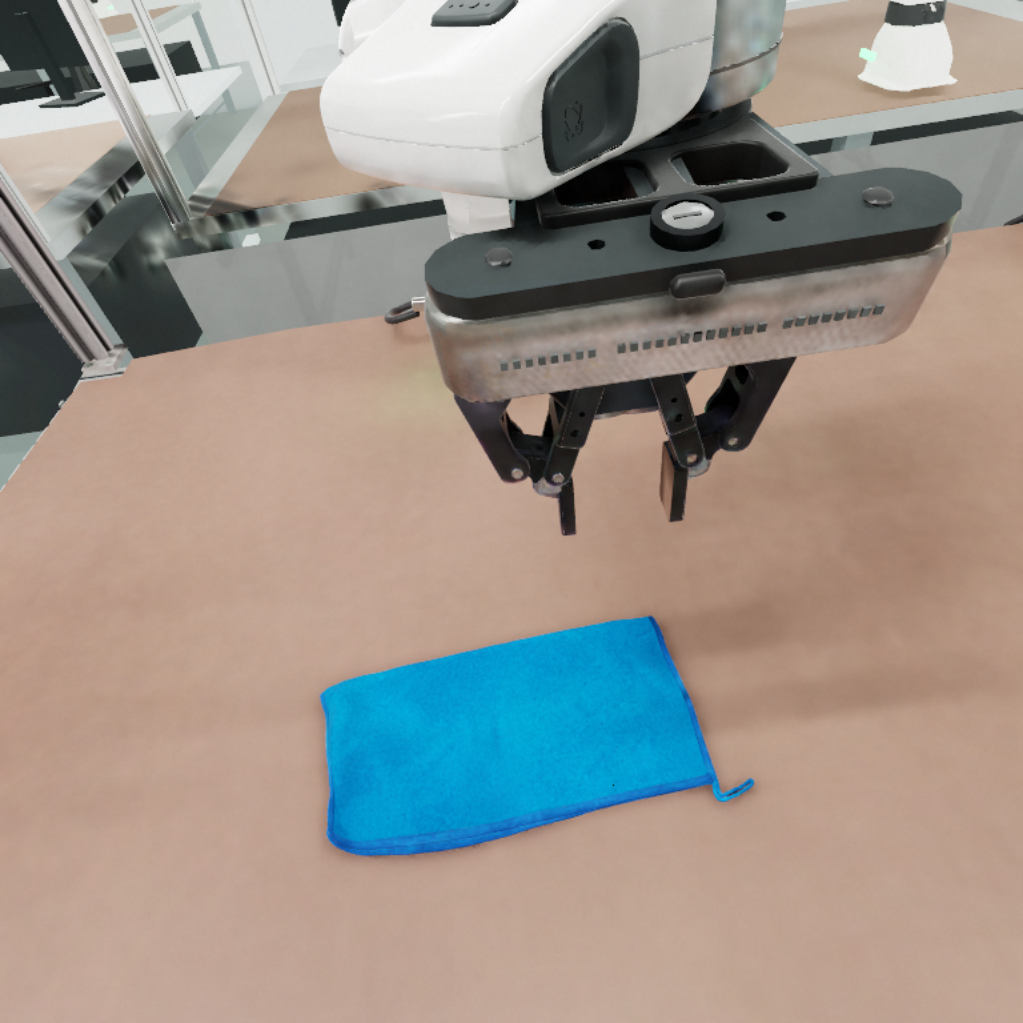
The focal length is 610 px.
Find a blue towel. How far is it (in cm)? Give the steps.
Position in the image: (412, 777)
Edges: (327, 770), (693, 706)
Size in pixels = sqrt((693 - 327)^2 + (770 - 706)^2) = 372 px
Physical size: about 29.2 cm
Depth = focal length * physical size / size in pixels = 610 * 29.2 / 372 = 47.9 cm
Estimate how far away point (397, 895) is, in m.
0.42
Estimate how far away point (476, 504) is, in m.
0.67
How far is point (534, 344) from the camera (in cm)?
14.2
